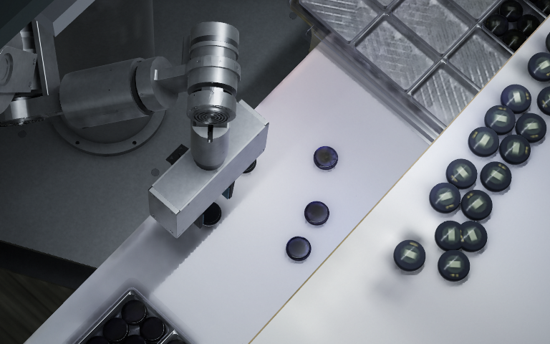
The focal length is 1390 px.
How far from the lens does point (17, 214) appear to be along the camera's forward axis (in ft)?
7.04

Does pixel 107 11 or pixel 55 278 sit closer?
pixel 107 11

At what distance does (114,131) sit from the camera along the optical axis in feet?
7.03

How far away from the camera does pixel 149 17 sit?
1903mm

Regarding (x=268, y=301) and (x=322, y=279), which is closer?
(x=322, y=279)

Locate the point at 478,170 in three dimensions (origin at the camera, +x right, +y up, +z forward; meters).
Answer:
(0.205, 0.001, 1.402)

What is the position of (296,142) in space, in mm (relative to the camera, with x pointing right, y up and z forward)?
(27, 37, 1795)

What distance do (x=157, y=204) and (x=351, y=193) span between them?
1.063ft

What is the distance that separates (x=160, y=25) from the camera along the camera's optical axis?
227.7cm

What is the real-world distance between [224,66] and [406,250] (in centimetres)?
26.3

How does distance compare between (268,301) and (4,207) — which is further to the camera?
(4,207)

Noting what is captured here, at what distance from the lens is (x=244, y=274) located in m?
1.73

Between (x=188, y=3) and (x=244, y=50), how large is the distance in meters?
0.12

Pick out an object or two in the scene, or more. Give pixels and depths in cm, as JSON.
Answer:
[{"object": "dark round disc", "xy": [503, 125], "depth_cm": 141.1}]

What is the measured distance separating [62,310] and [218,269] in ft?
0.64

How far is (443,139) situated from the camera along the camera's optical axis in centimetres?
141.2

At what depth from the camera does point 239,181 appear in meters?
1.77

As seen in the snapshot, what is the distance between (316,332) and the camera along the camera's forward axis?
52.49 inches
